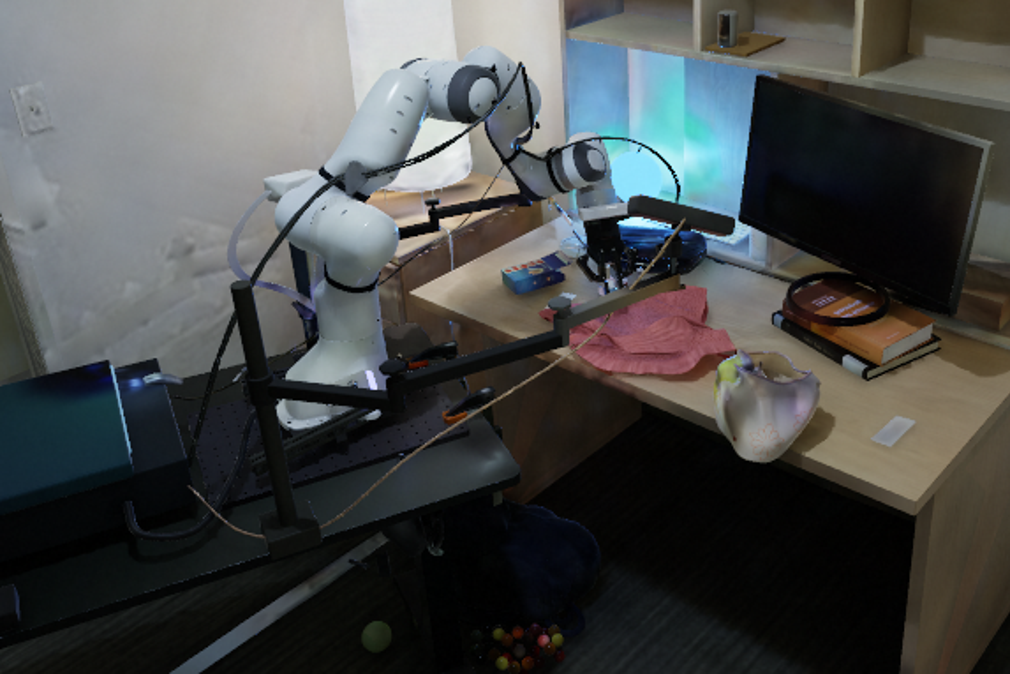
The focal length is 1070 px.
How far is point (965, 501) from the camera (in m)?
1.943
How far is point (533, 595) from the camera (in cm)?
244.3
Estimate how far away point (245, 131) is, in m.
3.014
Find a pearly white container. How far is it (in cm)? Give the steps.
Location: (785, 406)
Edge pixels: (715, 375), (801, 431)
Size in the image = √((801 - 715)² + (431 - 375)²) = 103 px
Physical size ≈ 17.6 cm
Depth = focal length · physical size / size in the image = 1070 · 17.6 / 103 = 182.8 cm
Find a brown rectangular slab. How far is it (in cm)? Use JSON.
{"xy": [753, 46], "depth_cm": 233.8}
